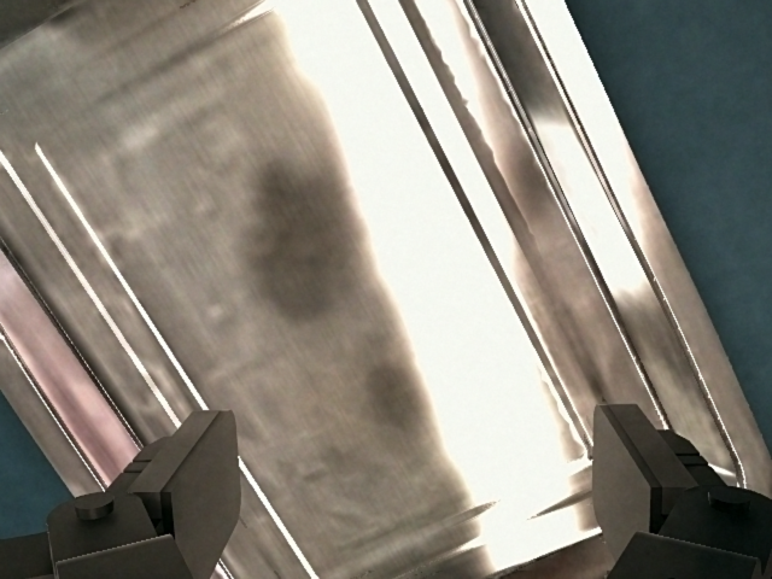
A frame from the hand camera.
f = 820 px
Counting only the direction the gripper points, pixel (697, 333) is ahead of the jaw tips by 0.078 meters.
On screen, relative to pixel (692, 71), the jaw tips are lower.
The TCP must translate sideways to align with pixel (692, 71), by 0.072 meters to the right.
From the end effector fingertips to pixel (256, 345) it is 0.099 meters.
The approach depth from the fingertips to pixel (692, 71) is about 0.087 meters.
